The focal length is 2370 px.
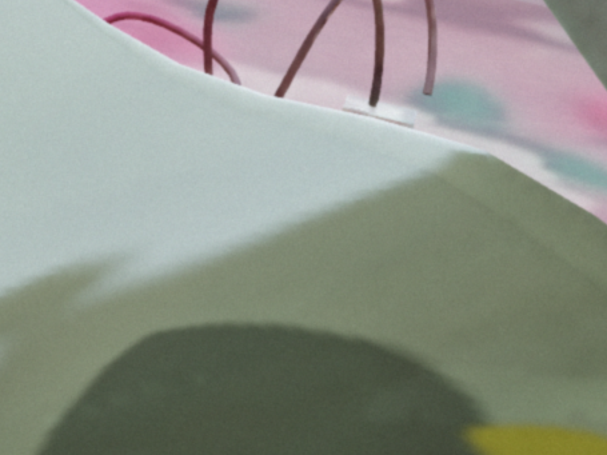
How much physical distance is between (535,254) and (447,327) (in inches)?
0.90

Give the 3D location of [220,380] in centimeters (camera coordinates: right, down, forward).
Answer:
(-0.9, 1.8, 27.1)

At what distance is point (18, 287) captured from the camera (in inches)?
13.13

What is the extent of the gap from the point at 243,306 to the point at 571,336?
0.042 metres

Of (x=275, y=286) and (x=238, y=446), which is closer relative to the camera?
(x=238, y=446)

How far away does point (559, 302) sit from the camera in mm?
282

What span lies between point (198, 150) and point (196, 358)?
0.092m

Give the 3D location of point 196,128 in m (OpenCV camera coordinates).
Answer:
(-0.017, -0.016, 0.375)

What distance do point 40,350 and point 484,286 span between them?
57 mm

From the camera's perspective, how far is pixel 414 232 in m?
0.305

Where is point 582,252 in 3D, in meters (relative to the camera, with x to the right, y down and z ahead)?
(0.035, 0.003, 0.293)

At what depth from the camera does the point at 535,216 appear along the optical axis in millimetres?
302

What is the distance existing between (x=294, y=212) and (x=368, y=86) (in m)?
1.582

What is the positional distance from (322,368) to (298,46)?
5.815 feet

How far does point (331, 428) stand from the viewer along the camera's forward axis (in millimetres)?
260

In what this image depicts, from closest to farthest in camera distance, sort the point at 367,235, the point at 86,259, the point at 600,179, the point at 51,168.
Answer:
the point at 367,235
the point at 86,259
the point at 51,168
the point at 600,179

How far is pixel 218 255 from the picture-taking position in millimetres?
315

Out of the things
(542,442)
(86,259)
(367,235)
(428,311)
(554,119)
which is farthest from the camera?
(554,119)

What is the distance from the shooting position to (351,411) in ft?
0.861

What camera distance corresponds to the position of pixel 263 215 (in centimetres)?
32.7

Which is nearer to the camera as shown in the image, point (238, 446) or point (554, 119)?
point (238, 446)

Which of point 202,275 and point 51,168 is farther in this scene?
point 51,168

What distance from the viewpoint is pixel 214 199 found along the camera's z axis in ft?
1.124
